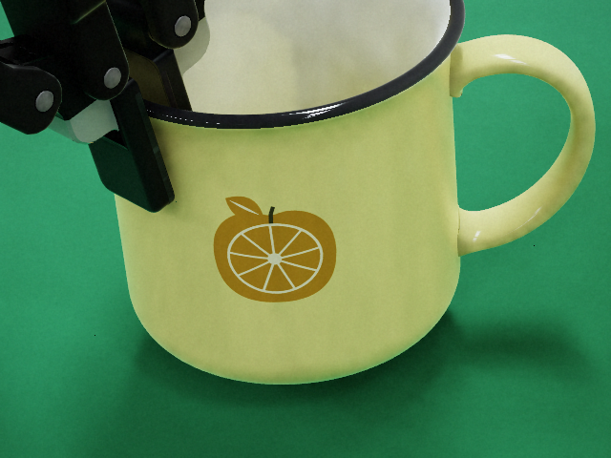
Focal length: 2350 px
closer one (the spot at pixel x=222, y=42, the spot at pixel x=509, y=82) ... spot at pixel x=222, y=42
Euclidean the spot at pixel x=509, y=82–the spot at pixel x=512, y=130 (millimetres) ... 27
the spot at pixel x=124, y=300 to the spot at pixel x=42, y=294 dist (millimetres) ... 24
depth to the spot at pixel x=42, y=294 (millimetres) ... 655
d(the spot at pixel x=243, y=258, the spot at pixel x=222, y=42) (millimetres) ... 81
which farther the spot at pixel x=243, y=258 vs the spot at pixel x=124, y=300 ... spot at pixel x=124, y=300
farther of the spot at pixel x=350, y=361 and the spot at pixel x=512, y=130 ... spot at pixel x=512, y=130
